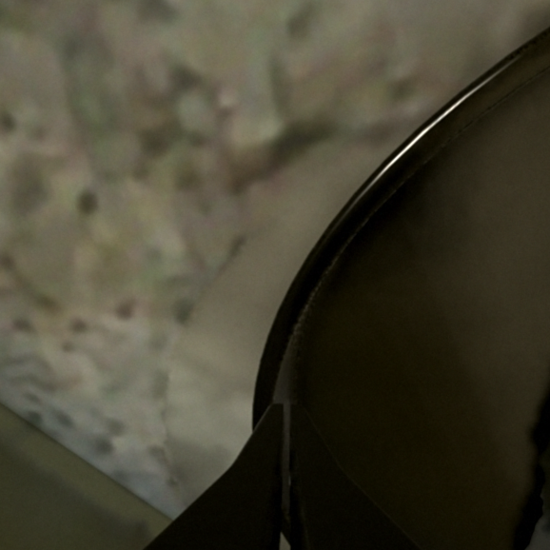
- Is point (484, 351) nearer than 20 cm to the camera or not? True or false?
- True.
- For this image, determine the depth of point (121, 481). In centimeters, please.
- The range from the camera to point (121, 481) is 20.7 cm.
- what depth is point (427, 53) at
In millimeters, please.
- The range from the camera to point (427, 53) is 102 mm.
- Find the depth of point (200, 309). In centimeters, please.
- The camera is separated from point (200, 309) by 14.9 cm.
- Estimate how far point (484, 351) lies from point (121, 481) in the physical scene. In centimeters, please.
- Between point (121, 481) and point (484, 351), the distance is 17.2 cm.
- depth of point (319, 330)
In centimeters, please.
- From the viewpoint of this photo, point (319, 330) is 14.2 cm away.
